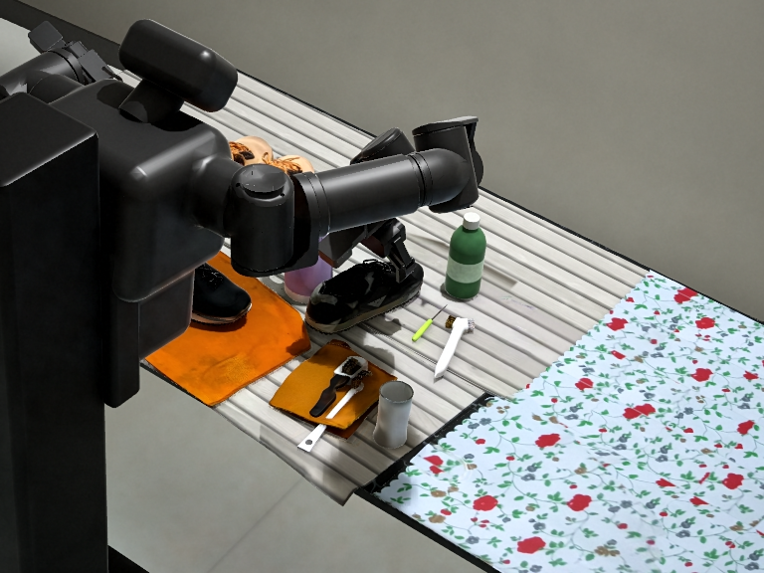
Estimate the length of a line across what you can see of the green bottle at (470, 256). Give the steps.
Physical size ≈ 6.2 cm
Endpoints: (448, 253), (484, 258)
Apparent size = √((484 − 448)² + (258 − 253)²) = 36 px
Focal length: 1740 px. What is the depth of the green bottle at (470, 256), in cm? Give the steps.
Distance = focal length × physical size / apparent size = 1740 × 6.2 / 36 = 299.7 cm
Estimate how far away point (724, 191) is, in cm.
407.3
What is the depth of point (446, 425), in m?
2.831
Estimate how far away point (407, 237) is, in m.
3.214
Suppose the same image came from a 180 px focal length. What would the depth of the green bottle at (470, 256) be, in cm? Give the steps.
Distance = focal length × physical size / apparent size = 180 × 6.2 / 36 = 31.0 cm
